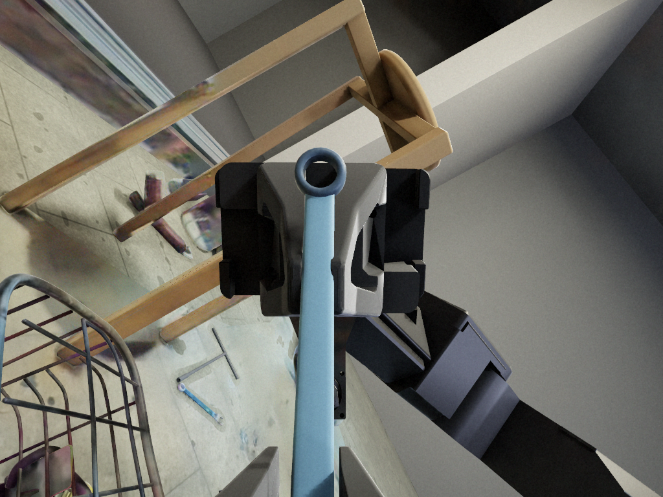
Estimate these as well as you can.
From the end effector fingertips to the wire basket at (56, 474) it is 372 mm.
